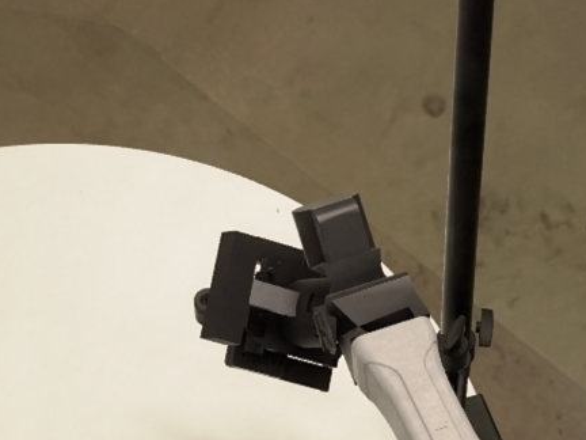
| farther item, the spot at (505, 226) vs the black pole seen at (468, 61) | the spot at (505, 226) |
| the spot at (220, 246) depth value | 2.2 metres |
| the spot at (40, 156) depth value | 2.7 metres |
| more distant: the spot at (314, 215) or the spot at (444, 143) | the spot at (444, 143) |
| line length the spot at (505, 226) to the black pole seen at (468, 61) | 1.5 metres |
